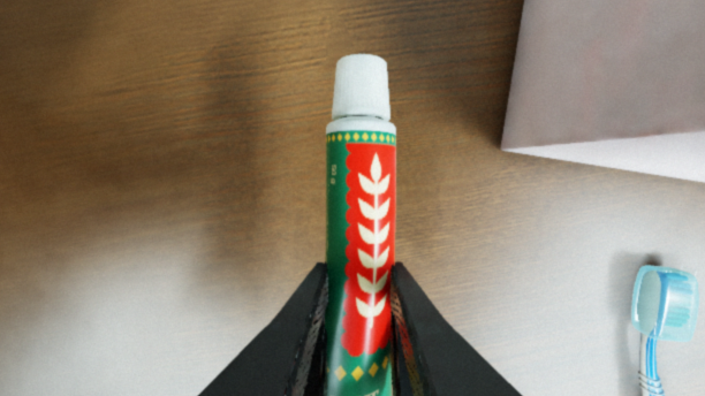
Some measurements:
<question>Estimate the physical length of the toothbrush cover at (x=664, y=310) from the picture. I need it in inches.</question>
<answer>1.4</answer>
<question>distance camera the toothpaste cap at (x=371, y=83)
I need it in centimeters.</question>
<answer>7.9</answer>
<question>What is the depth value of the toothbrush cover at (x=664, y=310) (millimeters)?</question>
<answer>140</answer>
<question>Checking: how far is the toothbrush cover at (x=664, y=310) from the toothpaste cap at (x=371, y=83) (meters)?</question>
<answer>0.187</answer>
